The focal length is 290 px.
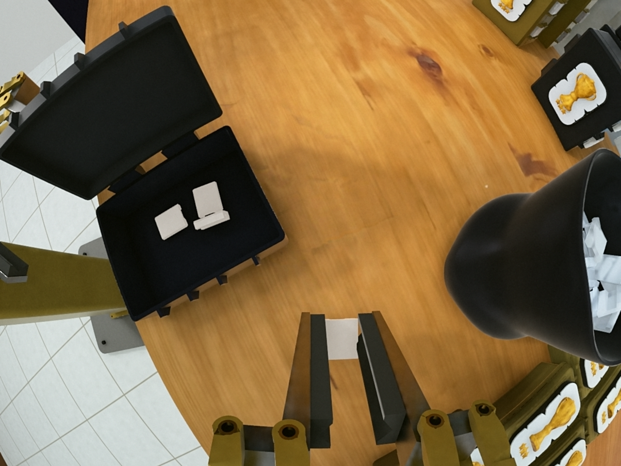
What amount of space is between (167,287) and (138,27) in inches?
6.91

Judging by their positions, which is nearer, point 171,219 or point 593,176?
point 593,176

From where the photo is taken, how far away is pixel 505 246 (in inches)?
5.47

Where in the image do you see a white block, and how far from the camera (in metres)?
(597, 237), 0.104 metres

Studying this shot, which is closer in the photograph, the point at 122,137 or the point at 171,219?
the point at 122,137

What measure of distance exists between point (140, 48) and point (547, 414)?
0.362m

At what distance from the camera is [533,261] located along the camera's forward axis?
0.341 feet

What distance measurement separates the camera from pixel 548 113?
22.8 cm

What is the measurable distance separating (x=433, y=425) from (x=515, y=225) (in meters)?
0.120

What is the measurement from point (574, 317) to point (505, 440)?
0.180 feet

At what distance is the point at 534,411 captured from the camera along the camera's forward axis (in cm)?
14.5

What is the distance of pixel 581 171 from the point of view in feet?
0.271

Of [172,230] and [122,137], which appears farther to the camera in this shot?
[172,230]

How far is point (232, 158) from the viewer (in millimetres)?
214

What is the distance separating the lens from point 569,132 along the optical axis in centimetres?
20.8

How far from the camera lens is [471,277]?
163 millimetres

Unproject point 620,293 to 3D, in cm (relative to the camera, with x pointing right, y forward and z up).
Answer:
(17.3, 9.0, -3.4)

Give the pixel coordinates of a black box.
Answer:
(593, 103)

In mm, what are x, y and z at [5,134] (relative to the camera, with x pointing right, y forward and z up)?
(-157, 81, 51)
